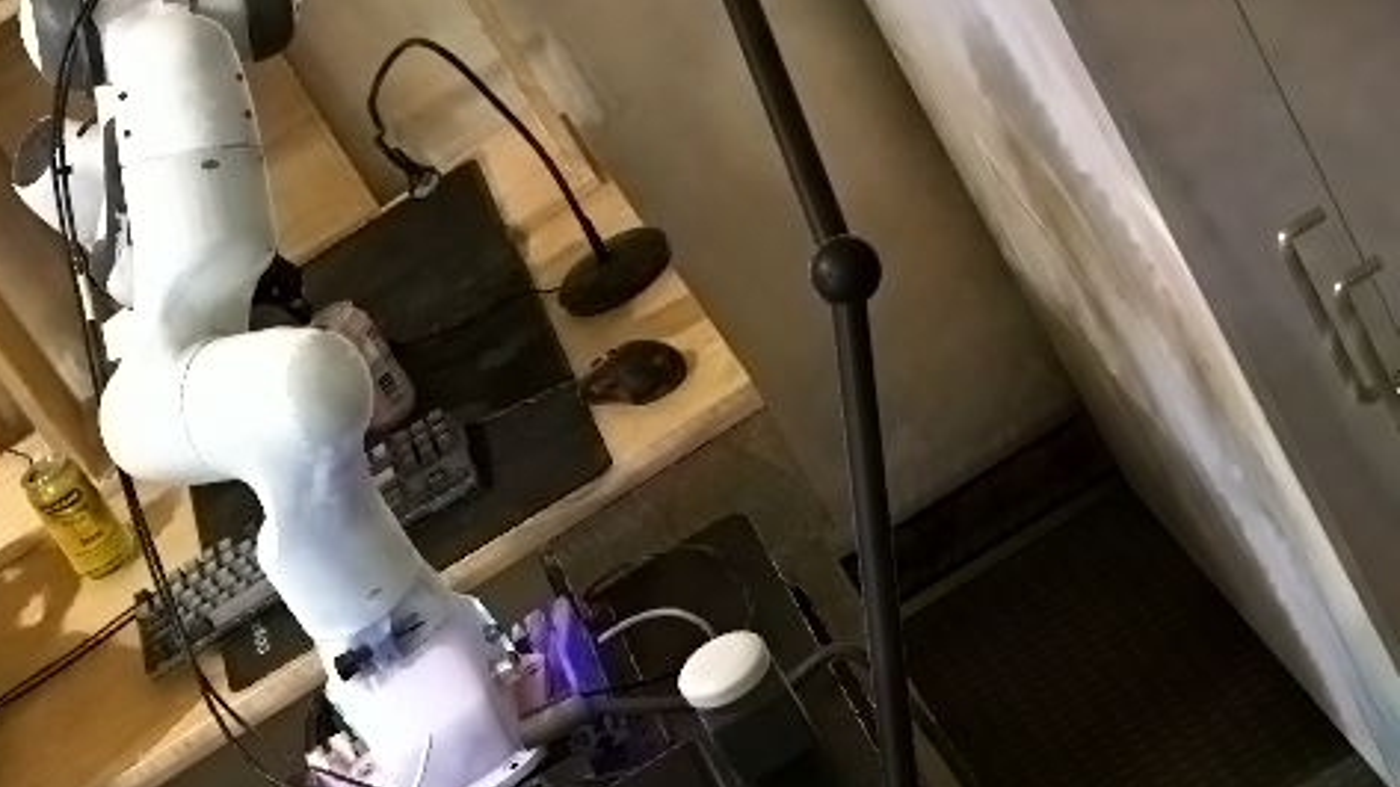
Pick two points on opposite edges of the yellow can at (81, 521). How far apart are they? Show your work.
Actual span ≈ 13.2 cm
Opposite edges: (38, 459), (115, 570)
Span in the image = √((115 - 38)² + (570 - 459)²) = 135 px
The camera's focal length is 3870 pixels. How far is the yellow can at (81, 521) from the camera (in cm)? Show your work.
Depth = focal length · actual span / span in the image = 3870 · 13.2 / 135 = 378.4 cm
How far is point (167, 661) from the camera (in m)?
3.572
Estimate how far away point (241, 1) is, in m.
3.004
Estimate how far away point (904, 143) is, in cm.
424.9
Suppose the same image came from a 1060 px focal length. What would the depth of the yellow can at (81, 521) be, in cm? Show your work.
Depth = focal length · actual span / span in the image = 1060 · 13.2 / 135 = 103.6 cm
